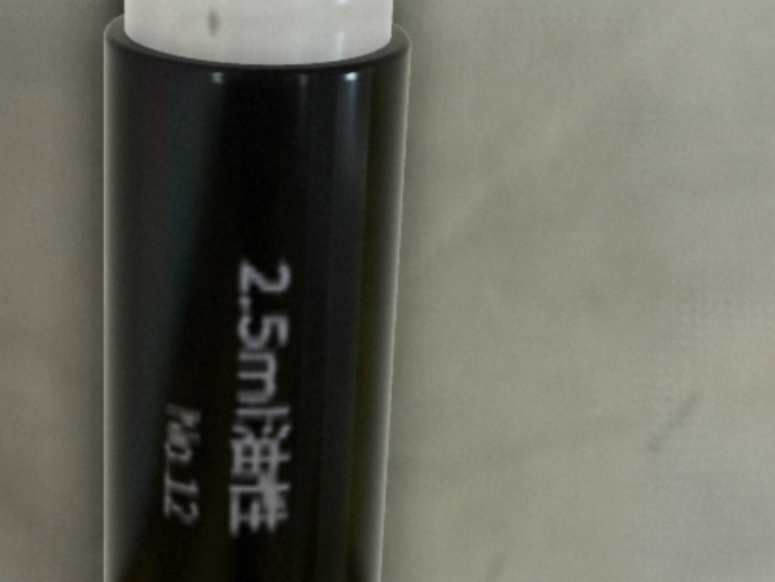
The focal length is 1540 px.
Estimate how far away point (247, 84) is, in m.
0.067
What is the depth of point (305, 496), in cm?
7.4
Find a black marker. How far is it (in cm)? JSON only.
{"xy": [250, 405], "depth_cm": 7.2}
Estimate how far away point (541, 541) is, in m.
0.101
